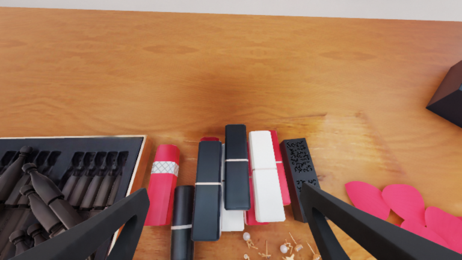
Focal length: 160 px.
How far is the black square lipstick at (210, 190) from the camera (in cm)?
12.4
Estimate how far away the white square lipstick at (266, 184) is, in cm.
13.2
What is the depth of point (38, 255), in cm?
4.8
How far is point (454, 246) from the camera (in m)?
0.140
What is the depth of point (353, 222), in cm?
6.5
